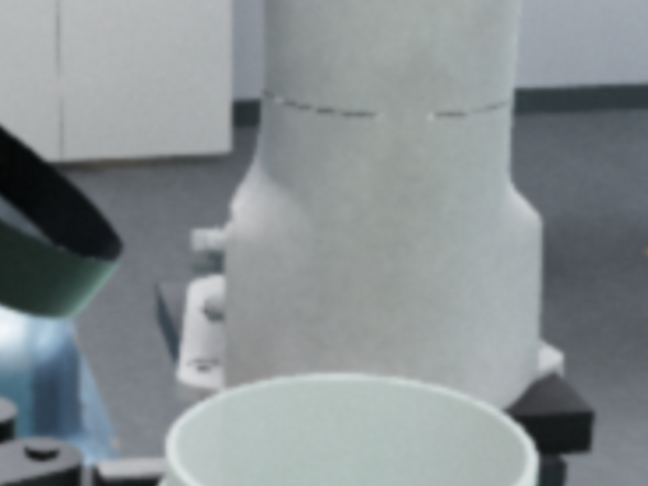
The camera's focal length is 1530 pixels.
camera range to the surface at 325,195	25.4 in
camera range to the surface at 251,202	26.6 in
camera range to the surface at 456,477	8.5 in
